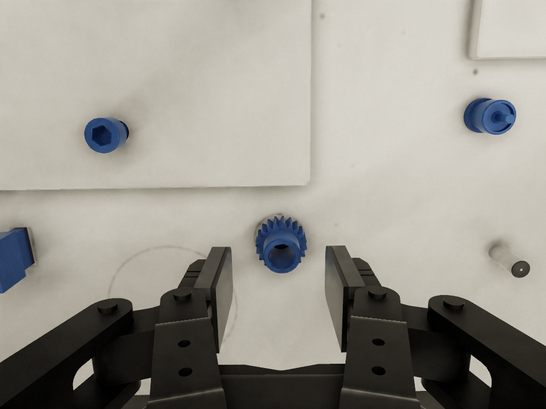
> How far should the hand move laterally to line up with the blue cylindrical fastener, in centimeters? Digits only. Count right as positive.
-5.9
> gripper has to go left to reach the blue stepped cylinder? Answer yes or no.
no
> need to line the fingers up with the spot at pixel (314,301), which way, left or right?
right
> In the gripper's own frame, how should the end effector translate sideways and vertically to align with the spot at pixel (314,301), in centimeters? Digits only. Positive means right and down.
1.7, 3.0
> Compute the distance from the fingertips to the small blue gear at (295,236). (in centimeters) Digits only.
2.7
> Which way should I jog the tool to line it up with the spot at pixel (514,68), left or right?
right
